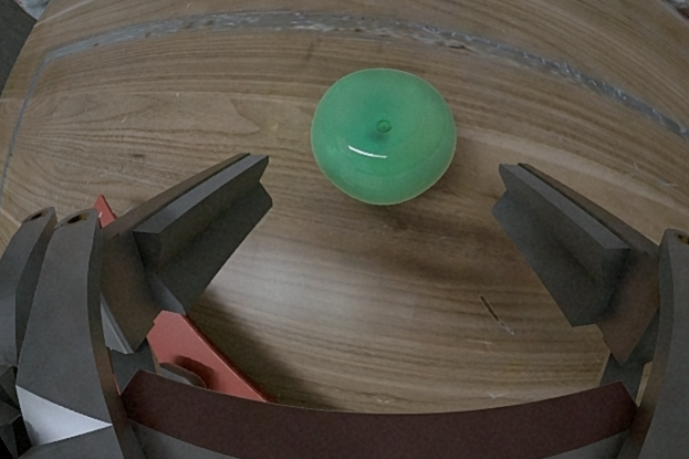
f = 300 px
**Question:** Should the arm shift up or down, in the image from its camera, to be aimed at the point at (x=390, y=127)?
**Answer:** up

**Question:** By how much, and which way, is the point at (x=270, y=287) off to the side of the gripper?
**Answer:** left by 7.4 cm

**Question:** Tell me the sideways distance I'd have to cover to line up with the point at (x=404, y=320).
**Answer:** right by 1.3 cm

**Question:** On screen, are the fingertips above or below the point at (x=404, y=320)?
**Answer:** above

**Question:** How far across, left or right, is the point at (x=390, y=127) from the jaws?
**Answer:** right by 0.3 cm

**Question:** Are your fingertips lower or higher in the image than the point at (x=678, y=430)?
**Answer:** higher

